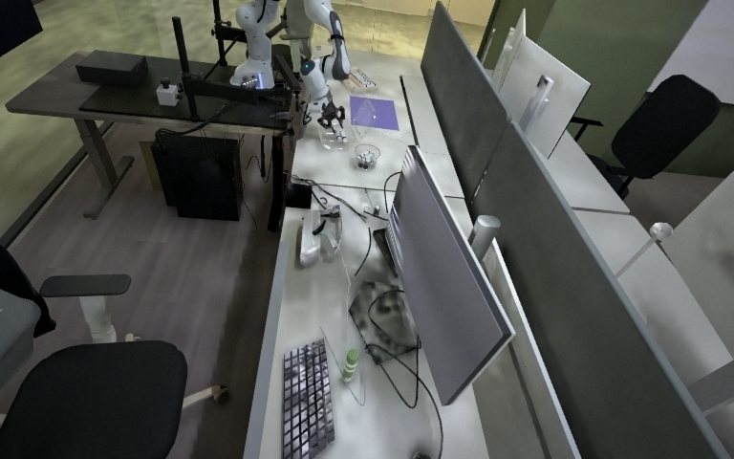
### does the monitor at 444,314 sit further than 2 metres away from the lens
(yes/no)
no

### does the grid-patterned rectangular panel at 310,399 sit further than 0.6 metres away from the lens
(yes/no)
yes

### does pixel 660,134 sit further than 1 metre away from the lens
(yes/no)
yes

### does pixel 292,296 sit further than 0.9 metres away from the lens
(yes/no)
yes

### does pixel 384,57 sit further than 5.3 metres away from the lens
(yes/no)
no

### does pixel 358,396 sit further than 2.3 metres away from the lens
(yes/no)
no

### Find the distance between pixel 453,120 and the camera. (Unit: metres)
2.02

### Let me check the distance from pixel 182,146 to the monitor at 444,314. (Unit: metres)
1.83

